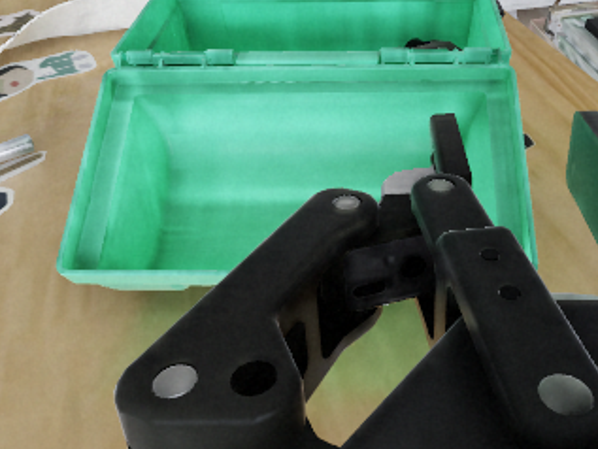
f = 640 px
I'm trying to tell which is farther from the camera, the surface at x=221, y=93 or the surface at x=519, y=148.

surface at x=221, y=93

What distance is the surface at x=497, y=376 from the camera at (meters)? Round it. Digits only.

0.08

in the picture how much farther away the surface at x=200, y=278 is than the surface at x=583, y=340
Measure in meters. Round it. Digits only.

0.10

